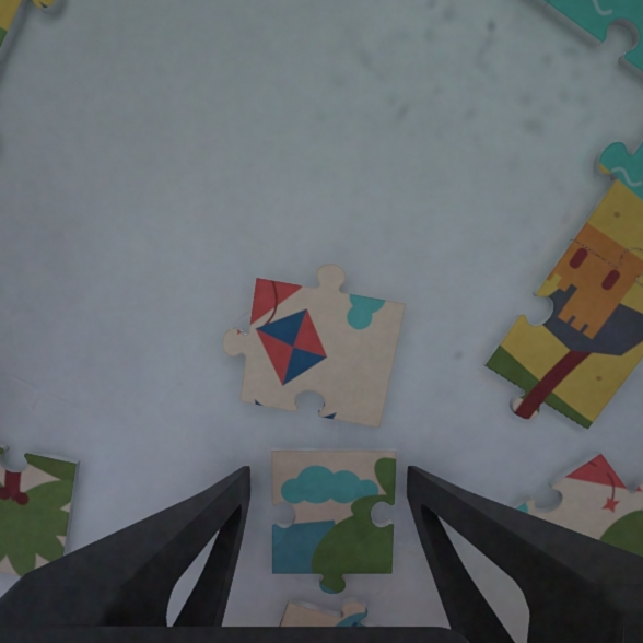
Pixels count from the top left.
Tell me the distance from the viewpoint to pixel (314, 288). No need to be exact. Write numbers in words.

Ten centimetres.

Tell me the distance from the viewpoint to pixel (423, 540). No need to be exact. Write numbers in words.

Ten centimetres.

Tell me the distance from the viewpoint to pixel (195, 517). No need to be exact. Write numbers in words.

Six centimetres.

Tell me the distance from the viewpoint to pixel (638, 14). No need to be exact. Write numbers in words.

Ten centimetres.

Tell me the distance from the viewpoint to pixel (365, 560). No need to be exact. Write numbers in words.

Twelve centimetres.

